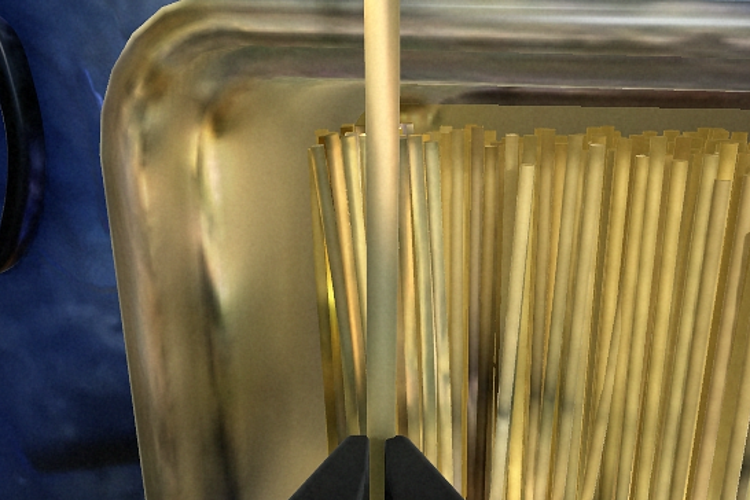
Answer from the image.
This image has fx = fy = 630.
How far are you from the thin stick at (743, 221)? Measure from the fingertips.

121 mm from the fingertips.

